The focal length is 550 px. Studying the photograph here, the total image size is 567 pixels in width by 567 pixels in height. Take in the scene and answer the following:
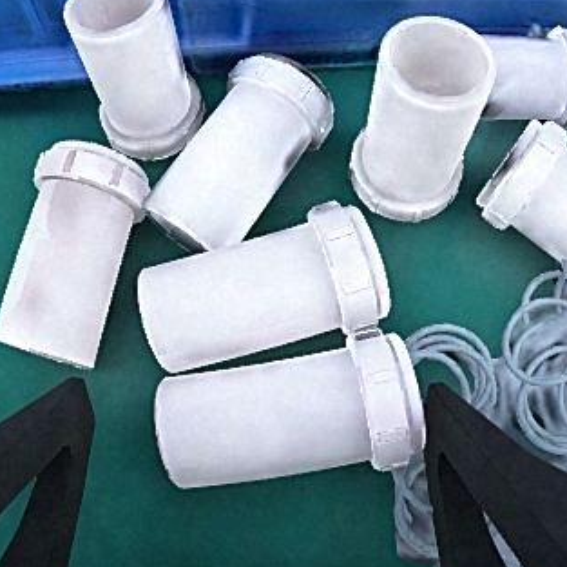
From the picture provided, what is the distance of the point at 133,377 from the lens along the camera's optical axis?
0.133 m

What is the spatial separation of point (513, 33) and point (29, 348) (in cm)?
15.8

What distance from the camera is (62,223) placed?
0.117m

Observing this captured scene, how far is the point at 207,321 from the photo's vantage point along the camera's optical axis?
0.113 m

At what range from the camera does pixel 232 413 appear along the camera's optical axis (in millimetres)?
105

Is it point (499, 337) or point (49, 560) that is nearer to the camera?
point (49, 560)

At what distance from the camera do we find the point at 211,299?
11.2cm

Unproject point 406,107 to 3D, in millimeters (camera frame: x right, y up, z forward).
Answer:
(24, 34, 101)

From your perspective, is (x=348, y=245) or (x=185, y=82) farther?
(x=185, y=82)

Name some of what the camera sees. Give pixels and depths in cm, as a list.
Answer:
- white fitting [374,394]: 10.1 cm

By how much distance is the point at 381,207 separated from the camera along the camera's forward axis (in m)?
0.137

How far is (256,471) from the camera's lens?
0.107 metres

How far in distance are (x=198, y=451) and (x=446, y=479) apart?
4.7 centimetres

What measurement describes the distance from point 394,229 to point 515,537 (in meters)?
0.091

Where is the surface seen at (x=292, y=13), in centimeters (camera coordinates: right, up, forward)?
(0.3, 7.8, 14.7)

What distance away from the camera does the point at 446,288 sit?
0.453 ft

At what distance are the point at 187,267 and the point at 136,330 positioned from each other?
0.099ft

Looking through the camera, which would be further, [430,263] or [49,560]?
[430,263]
